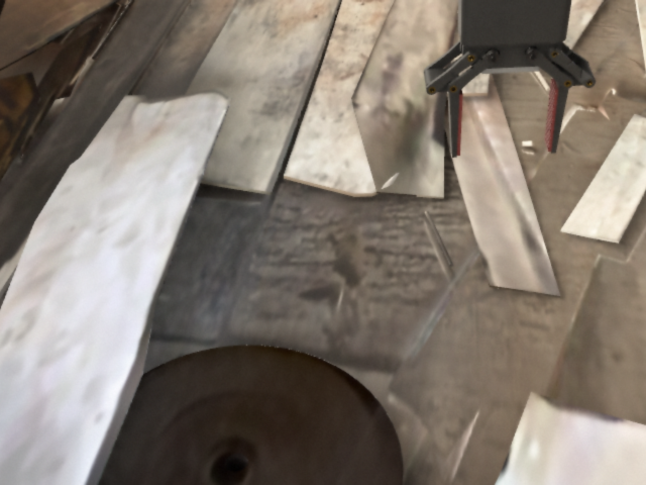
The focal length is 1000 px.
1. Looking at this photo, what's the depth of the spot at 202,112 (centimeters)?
Approx. 104.0cm.
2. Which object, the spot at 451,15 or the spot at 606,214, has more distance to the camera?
The spot at 451,15.
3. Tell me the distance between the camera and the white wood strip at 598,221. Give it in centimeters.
Approx. 94.8cm.
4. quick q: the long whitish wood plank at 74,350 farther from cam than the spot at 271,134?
No.
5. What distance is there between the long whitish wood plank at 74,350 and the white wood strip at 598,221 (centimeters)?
Approx. 49.7cm.
